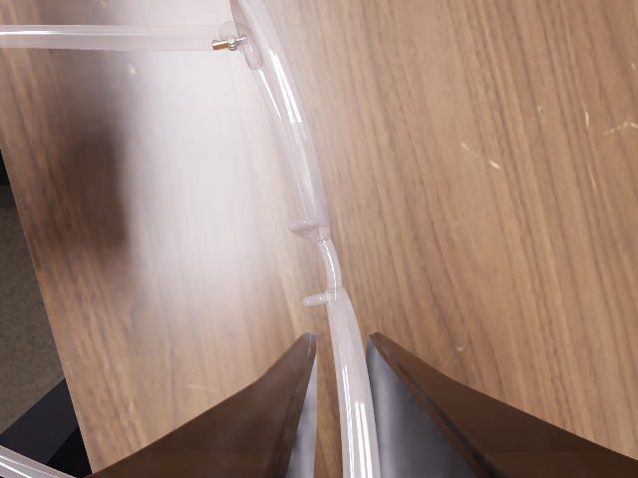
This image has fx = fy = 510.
The clear glasses @ (360,423) — depth?
85 millimeters
Guess how far the point at (199,351) is from the lens.
246 millimeters
Looking at this photo, is the point at (568,398) or the point at (57,400) farther from where the picture was taken?
The point at (57,400)
Depth of the point at (333,413) from the viewer?
256 millimeters
How far from the camera would you say the point at (432,336) is?
258 millimeters
Along the viewing direction, how far away is the point at (53,314)?
238 millimeters
